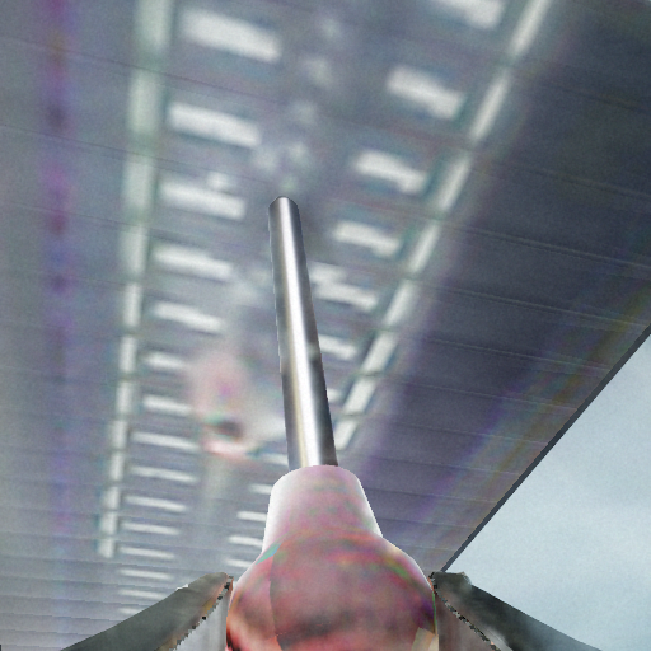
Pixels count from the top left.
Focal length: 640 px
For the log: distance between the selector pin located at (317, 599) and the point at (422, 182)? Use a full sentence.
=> The selector pin located at (317, 599) and the point at (422, 182) are 0.119 m apart.
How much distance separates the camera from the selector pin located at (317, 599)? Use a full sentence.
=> The photo places the selector pin located at (317, 599) at a depth of 0.072 m.
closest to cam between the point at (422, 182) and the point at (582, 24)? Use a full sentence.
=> For the point at (422, 182) versus the point at (582, 24), closer to the camera is the point at (582, 24).
